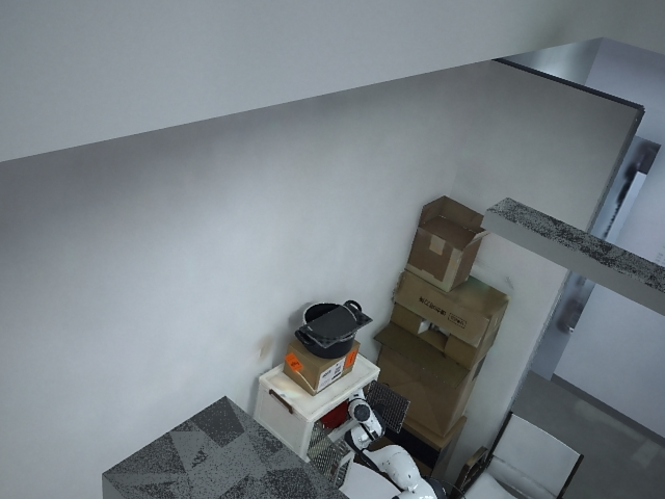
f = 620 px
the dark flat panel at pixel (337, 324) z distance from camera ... 2.53 m.
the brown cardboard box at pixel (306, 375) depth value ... 2.53 m.
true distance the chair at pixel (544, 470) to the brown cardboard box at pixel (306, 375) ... 1.80 m.
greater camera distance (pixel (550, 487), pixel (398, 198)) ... Pixel (550, 487).
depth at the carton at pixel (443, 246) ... 3.13 m.
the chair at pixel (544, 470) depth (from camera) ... 3.51 m.
